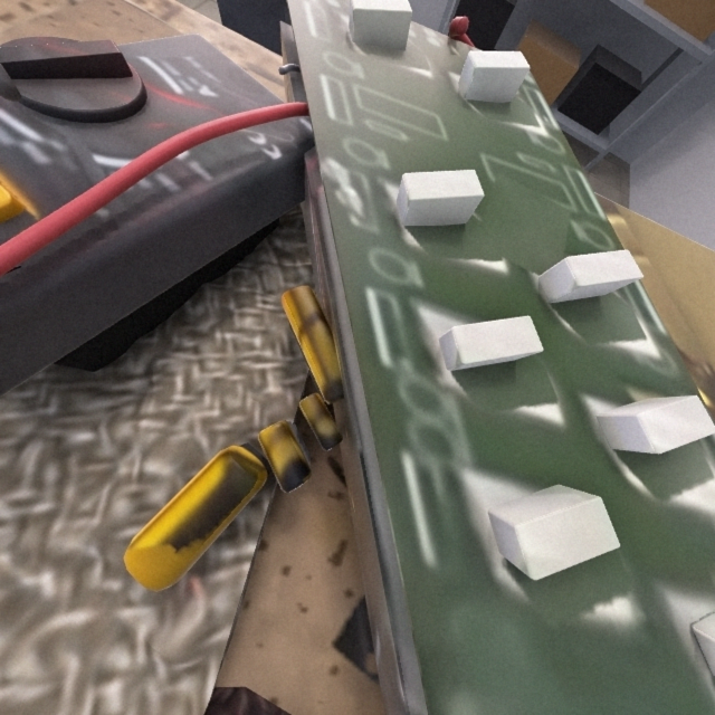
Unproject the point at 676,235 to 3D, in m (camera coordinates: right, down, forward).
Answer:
(0.186, -0.071, 0.129)

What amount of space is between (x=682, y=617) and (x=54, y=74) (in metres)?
0.21

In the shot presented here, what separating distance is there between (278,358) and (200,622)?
0.09 m

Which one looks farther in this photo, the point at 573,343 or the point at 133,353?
the point at 133,353

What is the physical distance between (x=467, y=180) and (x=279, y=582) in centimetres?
15.3

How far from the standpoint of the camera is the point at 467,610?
0.05 m

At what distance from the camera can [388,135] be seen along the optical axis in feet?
0.25

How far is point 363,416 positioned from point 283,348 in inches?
2.11

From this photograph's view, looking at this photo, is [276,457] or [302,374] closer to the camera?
[276,457]

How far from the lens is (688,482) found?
6.2 cm

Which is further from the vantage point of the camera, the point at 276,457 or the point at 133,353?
the point at 133,353

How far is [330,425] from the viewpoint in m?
0.07

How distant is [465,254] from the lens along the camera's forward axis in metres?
0.07

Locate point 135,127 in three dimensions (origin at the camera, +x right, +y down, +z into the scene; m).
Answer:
(-0.068, -0.070, 0.068)

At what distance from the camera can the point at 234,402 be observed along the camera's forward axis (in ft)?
0.29

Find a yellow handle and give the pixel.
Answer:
(201,526)

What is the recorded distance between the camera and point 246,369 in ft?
0.31

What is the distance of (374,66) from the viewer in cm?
8.4
